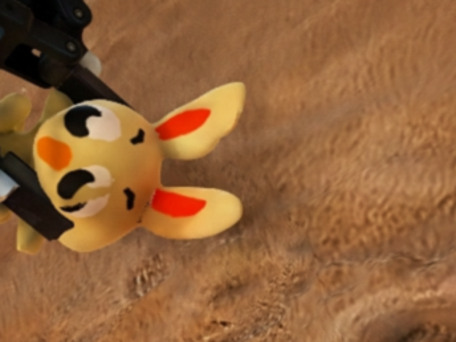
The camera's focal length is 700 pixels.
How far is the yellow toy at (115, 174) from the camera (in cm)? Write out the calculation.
Physical size ≈ 5.4 cm
Opposite edges: (113, 102), (118, 239)
Size in pixels = √((118 − 113)² + (239 − 102)²) = 137 px
Depth = focal length × physical size / size in pixels = 700 × 5.4 / 137 = 27.6 cm
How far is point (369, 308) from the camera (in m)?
0.23
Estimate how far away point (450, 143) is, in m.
0.27
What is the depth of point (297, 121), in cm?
32.6
